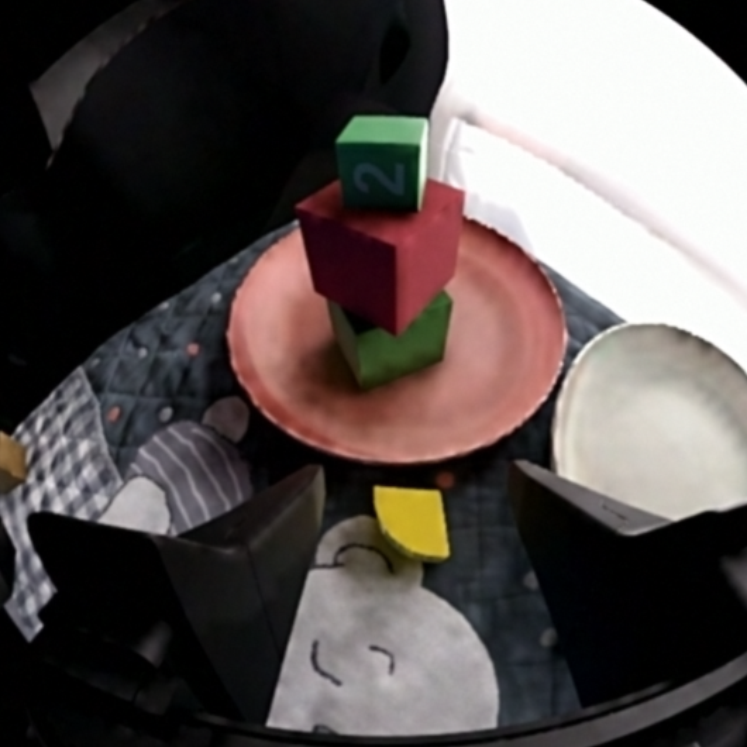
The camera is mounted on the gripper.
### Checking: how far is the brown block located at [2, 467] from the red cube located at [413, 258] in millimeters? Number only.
290

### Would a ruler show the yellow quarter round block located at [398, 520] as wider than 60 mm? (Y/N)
N.

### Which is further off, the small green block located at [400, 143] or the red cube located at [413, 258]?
red cube

